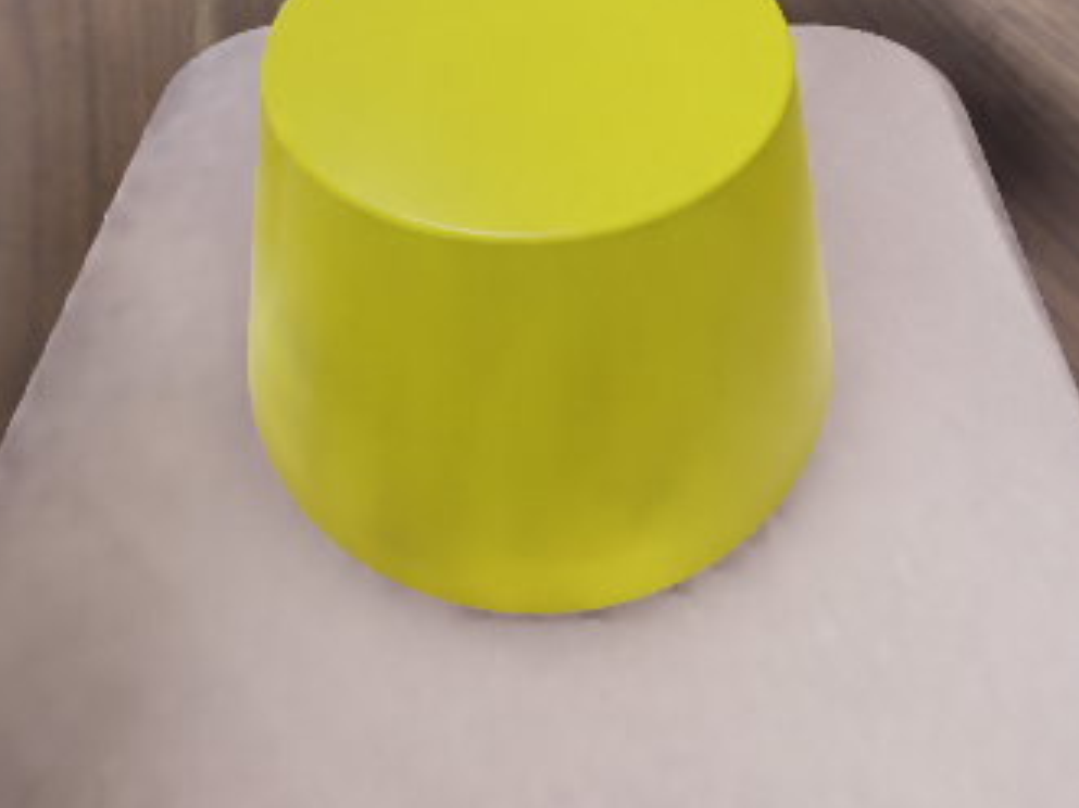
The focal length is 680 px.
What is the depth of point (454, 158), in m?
0.034
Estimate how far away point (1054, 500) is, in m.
0.057
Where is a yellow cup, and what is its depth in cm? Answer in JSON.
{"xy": [487, 206], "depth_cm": 3.3}
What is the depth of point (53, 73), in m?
0.186
